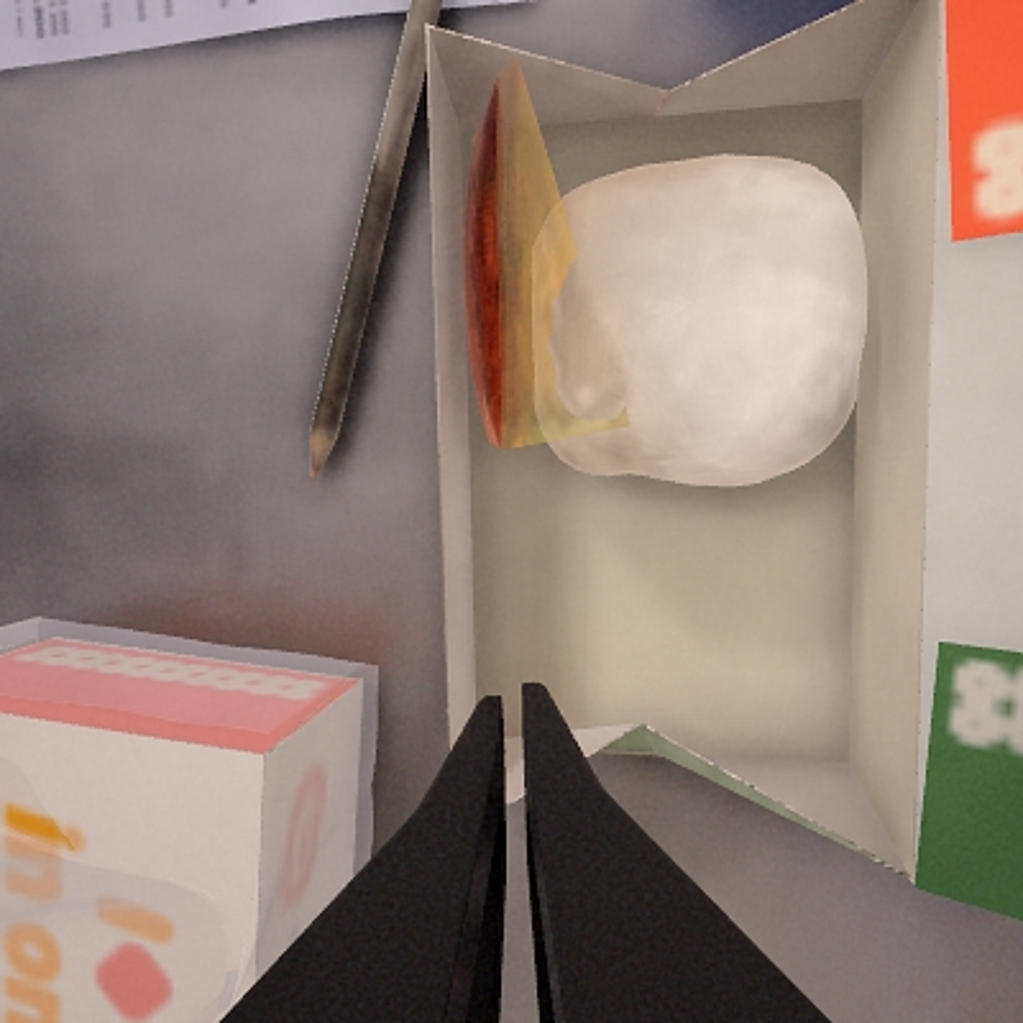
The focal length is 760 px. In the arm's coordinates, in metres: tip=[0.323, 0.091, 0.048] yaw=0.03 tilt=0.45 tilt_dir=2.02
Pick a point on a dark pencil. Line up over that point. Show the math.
Dark pencil: pixel (377, 218)
Spot straight below the gripper: (583, 595)
Gap right in the picture ≈ -0.052 m
Gap up in the picture ≈ 0.103 m
Picture right, in the arm's axes = (cos(yaw), sin(yaw)) = (cos(0.03), sin(0.03)) = (1.000, 0.030)
Picture up, in the arm's axes = (-sin(yaw), cos(yaw)) = (-0.030, 1.000)
Move = gap right × picture right + gap up × picture up = -0.052 × (1.000, 0.030) + 0.103 × (-0.030, 1.000) = (-0.055, 0.101) m
New position = tip + move = (0.323, 0.091) + (-0.055, 0.101) = (0.268, 0.192) m
Distance to move = √((-0.055)² + 0.101²) = 0.115 m
Lined up to begin with (within 0.02 m)? 0.115 ≥ 0.02, so no
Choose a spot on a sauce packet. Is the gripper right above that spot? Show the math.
Sauce packet: pixel (520, 223)
Spot straight below the gripper: (583, 595)
Gap right in the picture ≈ -0.008 m
Gap up in the picture ≈ 0.090 m
Picture right, in the arm's axes = (cos(yaw), sin(yaw)) = (cos(0.03), sin(0.03)) = (1.000, 0.030)
Picture up, in the arm's axes = (-sin(yaw), cos(yaw)) = (-0.030, 1.000)
Move = gap right × picture right + gap up × picture up = -0.008 × (1.000, 0.030) + 0.090 × (-0.030, 1.000) = (-0.011, 0.090) m
New position = tip + move = (0.323, 0.091) + (-0.011, 0.090) = (0.312, 0.181) m
Distance to move = √((-0.011)² + 0.090²) = 0.091 m
Lined up (within 0.02 m)? 0.091 ≥ 0.02, so no
